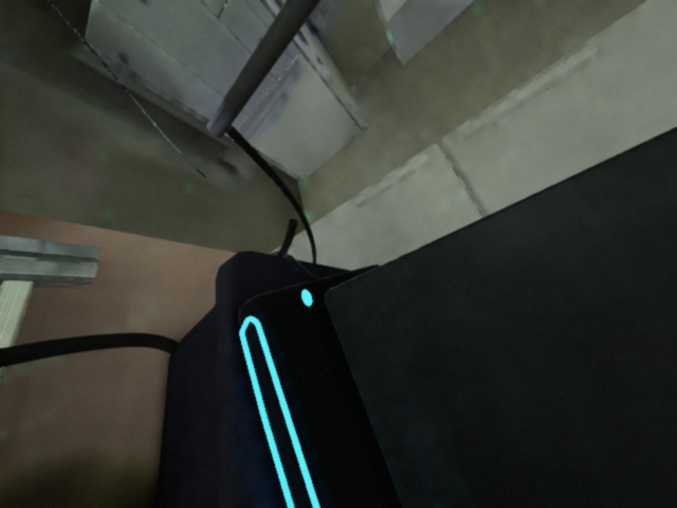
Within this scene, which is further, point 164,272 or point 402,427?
point 164,272

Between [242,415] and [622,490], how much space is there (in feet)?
0.61

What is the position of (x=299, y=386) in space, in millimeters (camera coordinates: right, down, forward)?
(-26, 88, 136)

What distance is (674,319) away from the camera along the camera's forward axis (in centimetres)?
7.4

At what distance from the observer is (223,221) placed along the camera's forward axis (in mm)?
1347

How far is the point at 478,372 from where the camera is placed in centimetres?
10.6

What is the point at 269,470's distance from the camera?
13.7 cm

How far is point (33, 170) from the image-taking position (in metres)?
0.78

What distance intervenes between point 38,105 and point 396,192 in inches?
60.80

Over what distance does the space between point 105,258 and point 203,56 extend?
5.082 ft

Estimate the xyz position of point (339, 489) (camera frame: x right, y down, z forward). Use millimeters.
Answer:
(0, 145, 126)

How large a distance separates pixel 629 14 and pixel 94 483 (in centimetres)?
124.6

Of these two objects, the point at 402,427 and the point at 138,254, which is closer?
the point at 402,427

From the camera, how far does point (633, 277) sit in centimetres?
7.9

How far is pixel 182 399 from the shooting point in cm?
21.9

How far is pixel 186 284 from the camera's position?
0.32 m

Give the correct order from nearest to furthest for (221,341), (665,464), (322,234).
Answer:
1. (665,464)
2. (221,341)
3. (322,234)
